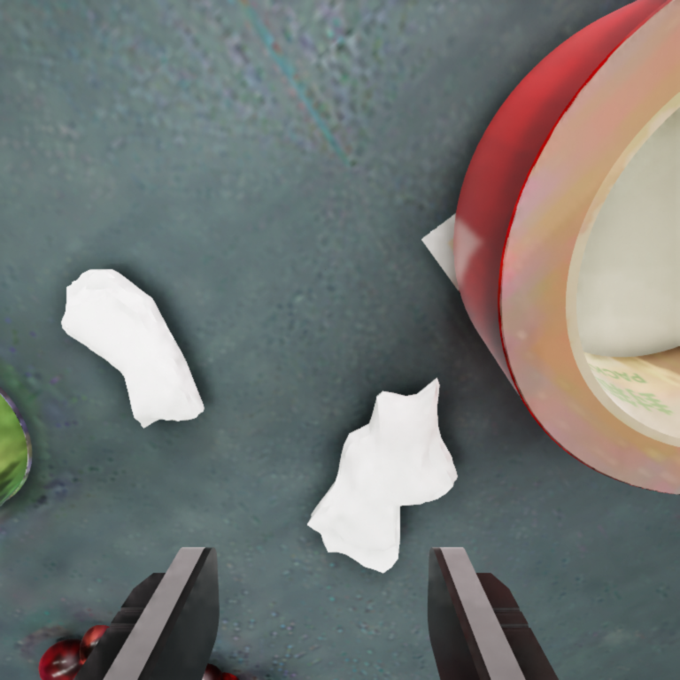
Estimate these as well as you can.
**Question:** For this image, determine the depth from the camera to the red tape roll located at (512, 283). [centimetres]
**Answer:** 9.0

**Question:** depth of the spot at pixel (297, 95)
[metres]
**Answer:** 0.121

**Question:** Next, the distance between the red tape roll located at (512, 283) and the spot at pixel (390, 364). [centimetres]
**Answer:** 6.4

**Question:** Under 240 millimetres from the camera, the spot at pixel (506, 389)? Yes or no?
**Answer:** Yes.

